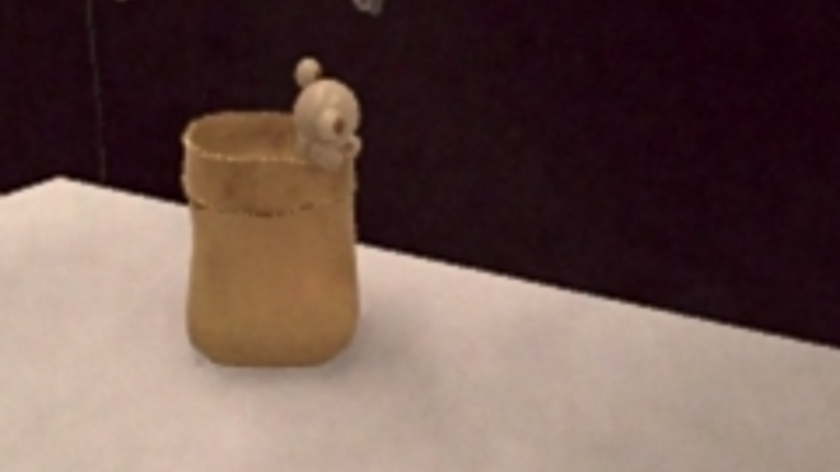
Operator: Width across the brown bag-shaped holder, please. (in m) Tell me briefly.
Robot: Just about 0.057 m.
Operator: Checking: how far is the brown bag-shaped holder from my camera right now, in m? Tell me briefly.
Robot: 0.281 m.
